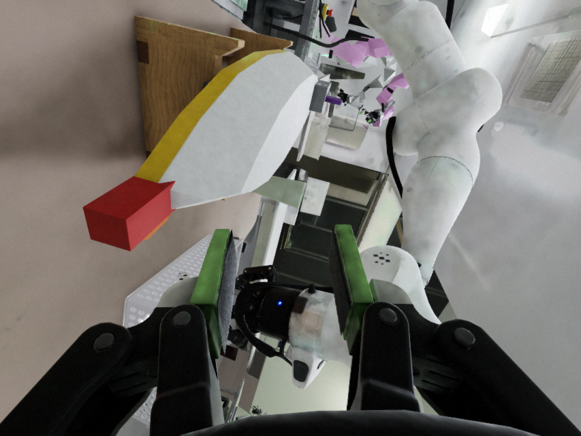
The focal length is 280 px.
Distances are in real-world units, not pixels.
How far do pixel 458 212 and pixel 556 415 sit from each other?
1.656ft

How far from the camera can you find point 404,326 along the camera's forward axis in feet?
0.256

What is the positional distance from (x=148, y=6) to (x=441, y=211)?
494mm

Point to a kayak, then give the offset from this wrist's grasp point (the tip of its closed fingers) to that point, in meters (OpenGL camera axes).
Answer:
[258, 120], offset (-0.023, 0.088, -0.102)

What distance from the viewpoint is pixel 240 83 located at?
232 mm

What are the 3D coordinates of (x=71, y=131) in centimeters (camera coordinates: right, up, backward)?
(-17.2, 6.8, -21.5)

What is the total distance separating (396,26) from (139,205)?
0.682 m

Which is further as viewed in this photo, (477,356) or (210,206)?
(210,206)

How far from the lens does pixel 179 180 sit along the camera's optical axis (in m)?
0.167

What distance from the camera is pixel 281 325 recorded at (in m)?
0.392

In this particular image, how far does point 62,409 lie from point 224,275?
0.051m

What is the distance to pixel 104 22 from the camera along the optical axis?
0.711 feet

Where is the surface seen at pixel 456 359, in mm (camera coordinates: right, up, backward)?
(41, -35, -72)

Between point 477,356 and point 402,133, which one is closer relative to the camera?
point 477,356

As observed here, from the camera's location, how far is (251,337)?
0.388m

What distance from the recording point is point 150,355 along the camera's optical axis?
0.246 feet

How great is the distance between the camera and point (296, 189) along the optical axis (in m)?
0.867

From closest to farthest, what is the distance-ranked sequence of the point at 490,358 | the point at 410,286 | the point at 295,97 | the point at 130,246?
the point at 490,358
the point at 130,246
the point at 295,97
the point at 410,286
